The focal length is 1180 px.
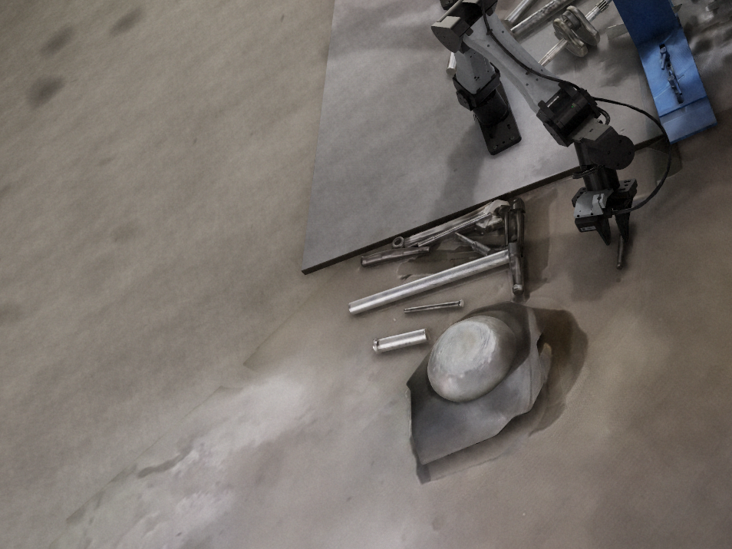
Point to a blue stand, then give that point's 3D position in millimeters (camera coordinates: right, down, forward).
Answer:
(675, 63), at (578, -394, 2195)

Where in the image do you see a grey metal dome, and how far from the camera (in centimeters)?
[491,352], 198.4 centimeters

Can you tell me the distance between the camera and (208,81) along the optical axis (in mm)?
3110

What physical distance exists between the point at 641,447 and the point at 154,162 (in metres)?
1.649

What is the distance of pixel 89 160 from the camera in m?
3.195

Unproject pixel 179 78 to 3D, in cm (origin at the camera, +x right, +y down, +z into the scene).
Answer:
(-50.6, -53.2, 319.8)

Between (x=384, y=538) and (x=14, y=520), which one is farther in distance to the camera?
(x=14, y=520)

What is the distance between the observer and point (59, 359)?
8.954 ft

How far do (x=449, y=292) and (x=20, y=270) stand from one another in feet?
4.441

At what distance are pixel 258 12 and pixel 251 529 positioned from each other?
1.584 metres

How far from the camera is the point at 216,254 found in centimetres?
264.8

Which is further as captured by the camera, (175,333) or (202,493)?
(175,333)

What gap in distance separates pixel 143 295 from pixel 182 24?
1.016 m

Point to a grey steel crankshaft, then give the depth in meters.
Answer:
[567,38], 2.326 meters

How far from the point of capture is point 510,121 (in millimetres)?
2344

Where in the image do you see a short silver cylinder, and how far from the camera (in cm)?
[389, 343], 216.9 cm

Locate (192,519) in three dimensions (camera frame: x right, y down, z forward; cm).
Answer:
(-32.5, 46.0, 220.5)

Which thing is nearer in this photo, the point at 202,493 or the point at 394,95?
the point at 202,493

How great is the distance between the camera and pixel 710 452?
1.732 meters

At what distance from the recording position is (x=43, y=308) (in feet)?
9.484

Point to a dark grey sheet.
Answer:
[452, 429]

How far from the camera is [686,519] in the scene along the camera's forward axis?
1.691m
